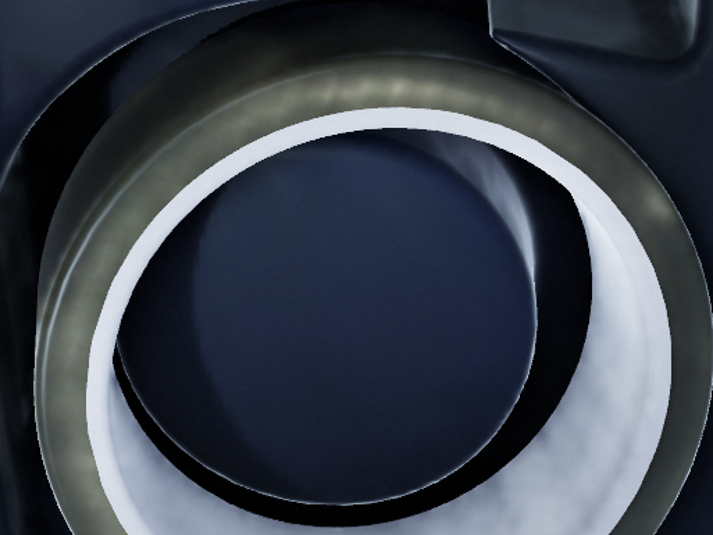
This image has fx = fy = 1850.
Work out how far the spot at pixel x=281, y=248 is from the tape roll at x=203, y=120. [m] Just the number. 0.016
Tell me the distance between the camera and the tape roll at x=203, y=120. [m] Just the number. 0.127
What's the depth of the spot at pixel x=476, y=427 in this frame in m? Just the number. 0.146
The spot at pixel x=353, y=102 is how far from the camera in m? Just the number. 0.128
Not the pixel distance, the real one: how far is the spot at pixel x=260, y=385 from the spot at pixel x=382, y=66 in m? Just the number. 0.031
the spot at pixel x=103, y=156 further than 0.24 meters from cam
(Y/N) N
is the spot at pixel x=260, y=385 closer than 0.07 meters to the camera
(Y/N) N
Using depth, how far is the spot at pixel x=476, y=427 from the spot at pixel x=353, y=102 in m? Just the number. 0.032
